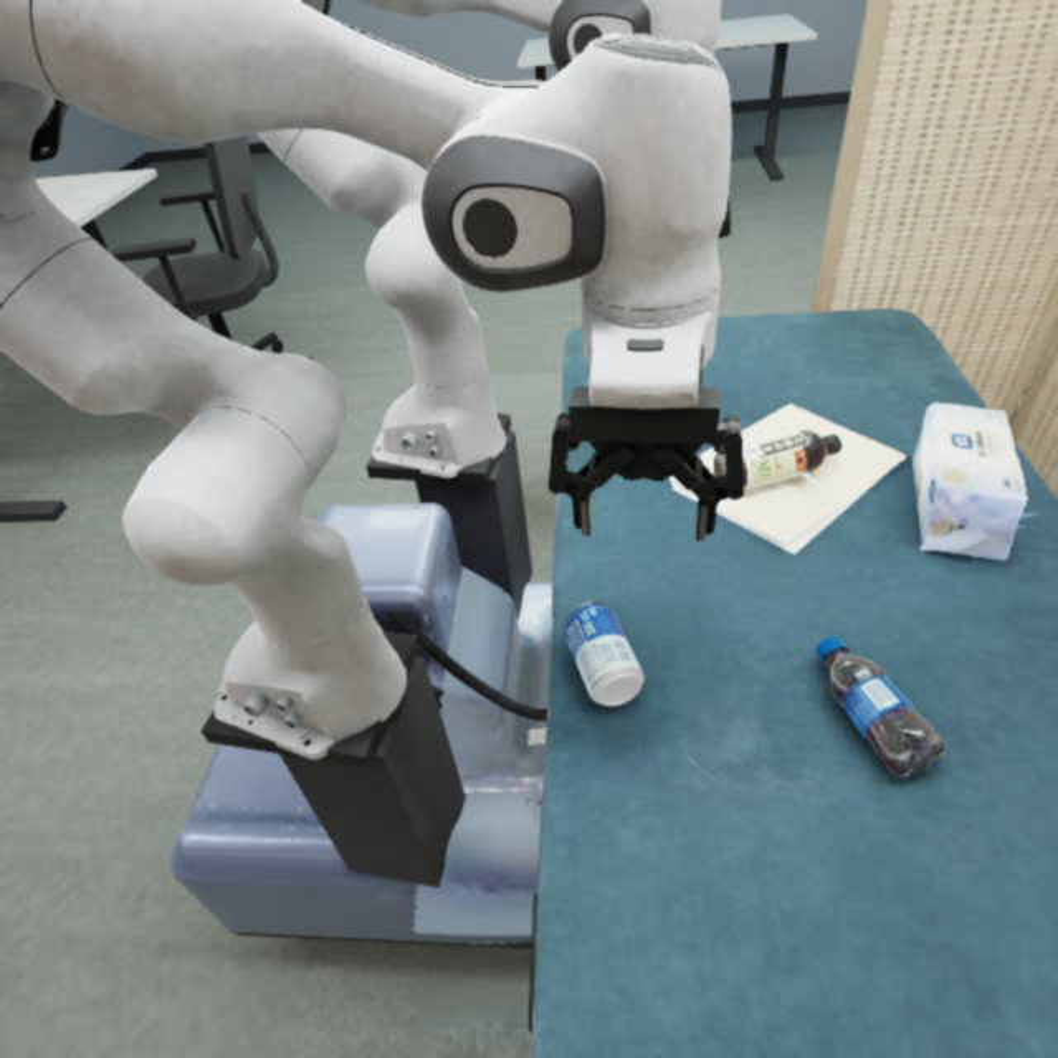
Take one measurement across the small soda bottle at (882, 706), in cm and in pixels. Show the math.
Physical size ≈ 5.5 cm
Edges: (857, 727), (900, 692)
Apparent size = √((900 − 857)² + (727 − 692)²) = 55 px
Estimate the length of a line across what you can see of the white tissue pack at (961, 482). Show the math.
Physical size ≈ 14.5 cm
Edges: (915, 486), (1022, 477)
Apparent size = √((1022 − 915)² + (486 − 477)²) = 107 px
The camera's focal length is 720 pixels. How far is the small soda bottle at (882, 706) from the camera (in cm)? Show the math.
Distance = focal length × physical size ÷ apparent size = 720 × 5.5 ÷ 55 = 72.0 cm
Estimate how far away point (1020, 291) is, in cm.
146.5
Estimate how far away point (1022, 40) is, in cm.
118.6
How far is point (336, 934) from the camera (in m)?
1.214
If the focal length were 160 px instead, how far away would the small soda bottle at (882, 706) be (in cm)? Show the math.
Distance = focal length × physical size ÷ apparent size = 160 × 5.5 ÷ 55 = 16.0 cm
